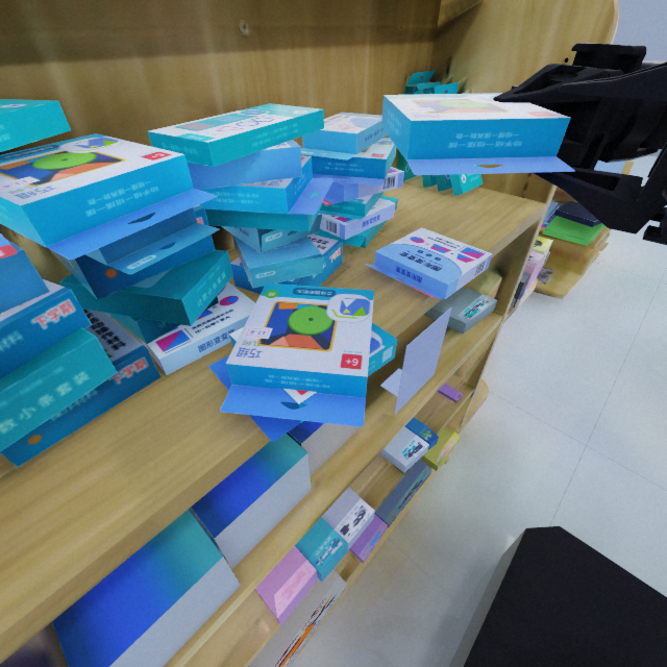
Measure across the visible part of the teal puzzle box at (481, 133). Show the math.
Physical size ≈ 13.2 cm
Endpoints: (387, 135), (564, 132)
Apparent size = √((564 − 387)² + (135 − 132)²) = 177 px
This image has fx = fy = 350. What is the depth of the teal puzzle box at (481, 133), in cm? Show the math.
Depth = focal length × physical size ÷ apparent size = 350 × 13.2 ÷ 177 = 26.1 cm
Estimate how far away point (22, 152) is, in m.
0.276
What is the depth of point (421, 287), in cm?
45.6
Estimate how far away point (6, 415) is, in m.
0.238
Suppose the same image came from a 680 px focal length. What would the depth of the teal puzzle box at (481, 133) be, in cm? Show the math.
Depth = focal length × physical size ÷ apparent size = 680 × 13.2 ÷ 177 = 50.7 cm
